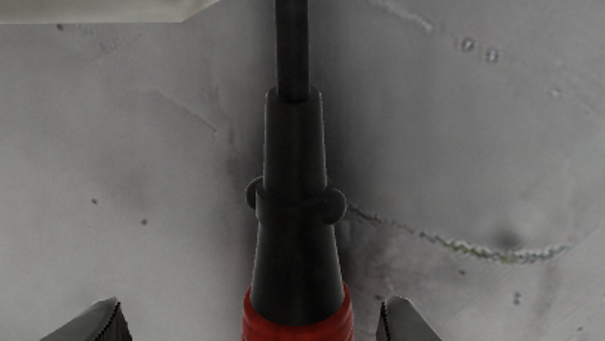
The surface at (463, 32) and the surface at (431, 96) are 0.4 in apart.
The estimated distance from the surface at (497, 188) to the surface at (271, 224) is 1.3 in.
Seen from the camera, the surface at (497, 188) lies at a depth of 4.1 in.
The surface at (162, 52) lies at roughly 4.5 in from the camera.
The surface at (455, 14) sits 3.7 in from the camera.
The camera is separated from the surface at (546, 301) by 4.3 in.
From the lens, the surface at (271, 224) is about 4.1 in away.
